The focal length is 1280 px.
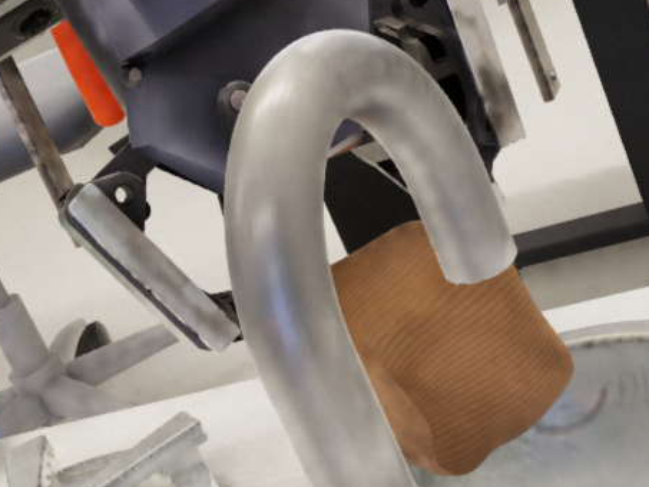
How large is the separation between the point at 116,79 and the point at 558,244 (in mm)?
1305

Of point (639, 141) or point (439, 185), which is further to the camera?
point (639, 141)

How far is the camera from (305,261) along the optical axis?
9.45 inches

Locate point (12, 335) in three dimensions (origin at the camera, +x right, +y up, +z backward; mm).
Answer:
(-378, -112, -1570)

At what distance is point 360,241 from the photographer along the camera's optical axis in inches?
29.48

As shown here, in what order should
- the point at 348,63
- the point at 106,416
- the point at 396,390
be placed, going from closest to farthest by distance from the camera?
the point at 348,63 < the point at 396,390 < the point at 106,416

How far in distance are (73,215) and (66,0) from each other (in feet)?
0.205

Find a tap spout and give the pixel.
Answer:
(337, 450)

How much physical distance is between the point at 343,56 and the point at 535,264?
139.7 cm

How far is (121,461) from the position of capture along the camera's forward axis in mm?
462

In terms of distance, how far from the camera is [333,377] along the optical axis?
0.795ft

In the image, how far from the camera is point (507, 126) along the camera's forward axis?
14.95 inches

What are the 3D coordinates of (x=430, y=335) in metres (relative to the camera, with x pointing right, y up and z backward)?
(0.029, -0.025, -0.350)

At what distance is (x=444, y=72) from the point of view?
1.288 feet

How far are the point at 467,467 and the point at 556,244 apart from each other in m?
1.270

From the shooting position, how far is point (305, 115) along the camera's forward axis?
0.250 meters

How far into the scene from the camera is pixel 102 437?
1.823 feet
